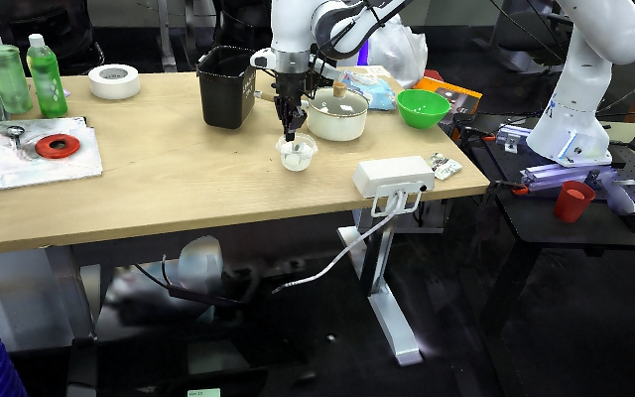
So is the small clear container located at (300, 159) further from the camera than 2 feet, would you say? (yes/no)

Yes.

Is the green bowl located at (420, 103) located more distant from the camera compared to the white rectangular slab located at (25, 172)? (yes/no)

Yes.

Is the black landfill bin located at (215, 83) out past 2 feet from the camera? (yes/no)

Yes.

